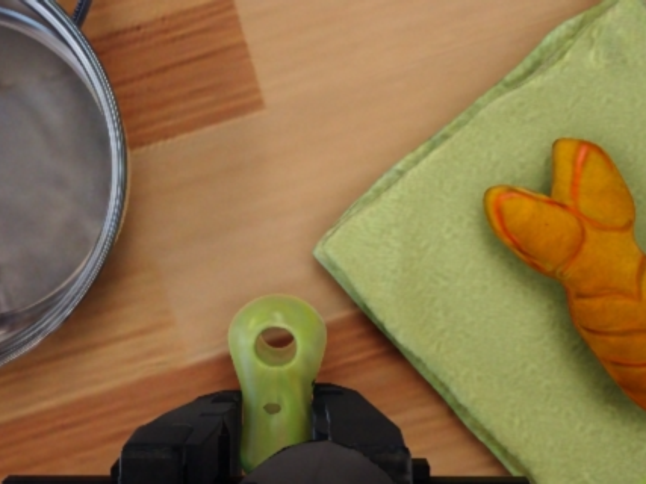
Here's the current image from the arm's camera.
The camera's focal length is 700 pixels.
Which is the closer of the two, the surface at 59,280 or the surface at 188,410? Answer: the surface at 188,410
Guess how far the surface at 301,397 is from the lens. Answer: 163mm
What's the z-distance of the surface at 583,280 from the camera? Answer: 169mm
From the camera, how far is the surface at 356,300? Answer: 184mm
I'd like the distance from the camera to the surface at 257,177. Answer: 187mm
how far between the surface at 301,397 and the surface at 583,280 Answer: 73mm
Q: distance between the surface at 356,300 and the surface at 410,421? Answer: 38mm
